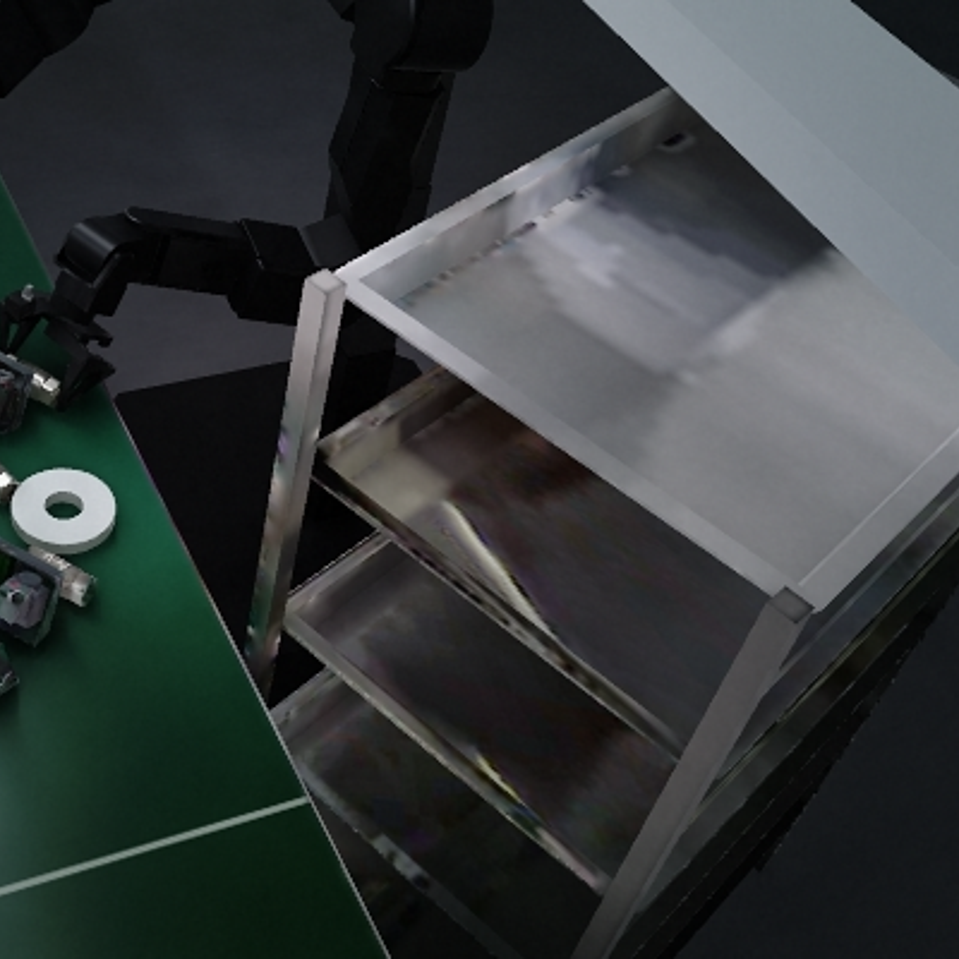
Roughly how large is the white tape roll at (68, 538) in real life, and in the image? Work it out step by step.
Real span ≈ 11.0 cm
Opposite edges: (11, 511), (115, 511)
Span in the image = 115 − 11 = 104 px
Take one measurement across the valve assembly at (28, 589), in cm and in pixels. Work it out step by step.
Real span ≈ 9.4 cm
Opposite edges: (11, 634), (44, 551)
Span in the image = √((44 − 11)² + (634 − 551)²) = 89 px
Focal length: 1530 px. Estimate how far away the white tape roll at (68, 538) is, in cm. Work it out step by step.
Distance from the camera = focal length × real span / span in the image = 1530 × 11.0 / 104 = 161.8 cm
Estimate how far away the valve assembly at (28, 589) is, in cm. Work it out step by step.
Distance from the camera = focal length × real span / span in the image = 1530 × 9.4 / 89 = 161.6 cm
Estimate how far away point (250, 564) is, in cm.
238.5
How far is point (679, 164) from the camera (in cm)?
151.6
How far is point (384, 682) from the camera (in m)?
1.562
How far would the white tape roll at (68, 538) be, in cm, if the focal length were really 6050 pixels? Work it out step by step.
Distance from the camera = focal length × real span / span in the image = 6050 × 11.0 / 104 = 639.9 cm
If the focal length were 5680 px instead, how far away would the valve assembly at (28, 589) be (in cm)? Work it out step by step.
Distance from the camera = focal length × real span / span in the image = 5680 × 9.4 / 89 = 599.9 cm
